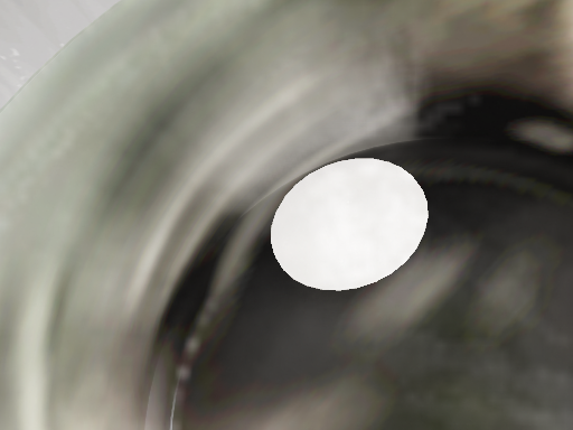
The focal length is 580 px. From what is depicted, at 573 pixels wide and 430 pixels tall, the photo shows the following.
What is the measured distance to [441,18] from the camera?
0.131 m

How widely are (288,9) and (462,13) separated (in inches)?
1.62

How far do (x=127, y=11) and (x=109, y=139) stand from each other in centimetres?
2.6

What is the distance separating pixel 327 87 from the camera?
6.03 inches

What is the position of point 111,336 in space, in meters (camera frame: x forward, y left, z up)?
(0.166, 0.050, -0.035)

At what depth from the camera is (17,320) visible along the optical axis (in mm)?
122

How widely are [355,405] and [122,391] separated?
7.8 cm

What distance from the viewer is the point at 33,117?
0.107m

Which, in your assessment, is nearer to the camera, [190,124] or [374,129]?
[190,124]

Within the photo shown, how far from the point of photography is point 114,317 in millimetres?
164

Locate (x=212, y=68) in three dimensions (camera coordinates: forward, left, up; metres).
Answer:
(0.123, 0.016, 0.031)

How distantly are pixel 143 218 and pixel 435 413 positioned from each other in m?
0.117

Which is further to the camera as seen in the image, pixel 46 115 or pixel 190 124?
pixel 190 124

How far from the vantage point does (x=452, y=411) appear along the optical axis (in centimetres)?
19.3

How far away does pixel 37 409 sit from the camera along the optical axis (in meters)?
0.137

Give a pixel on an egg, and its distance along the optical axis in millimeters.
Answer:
(356, 216), 172 millimeters

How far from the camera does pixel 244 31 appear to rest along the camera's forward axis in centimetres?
11.7
